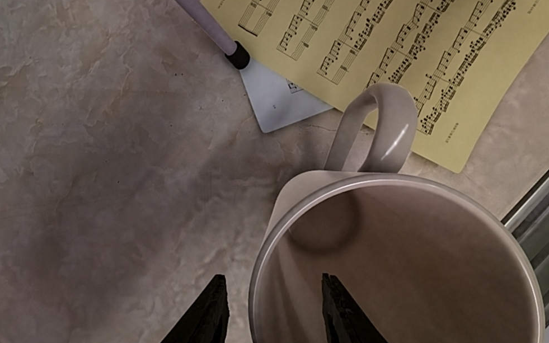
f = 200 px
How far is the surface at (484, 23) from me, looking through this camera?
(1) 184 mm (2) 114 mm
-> 1
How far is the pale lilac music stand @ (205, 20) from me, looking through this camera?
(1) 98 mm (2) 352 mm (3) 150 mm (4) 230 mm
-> 3
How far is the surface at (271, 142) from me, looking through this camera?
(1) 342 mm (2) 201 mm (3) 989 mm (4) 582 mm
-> 2
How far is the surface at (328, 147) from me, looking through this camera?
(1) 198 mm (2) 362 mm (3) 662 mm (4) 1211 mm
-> 1
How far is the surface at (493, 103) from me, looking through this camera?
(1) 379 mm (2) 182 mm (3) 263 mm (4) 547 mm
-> 2
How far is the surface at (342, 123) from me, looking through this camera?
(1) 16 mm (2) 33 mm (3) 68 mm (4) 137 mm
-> 4
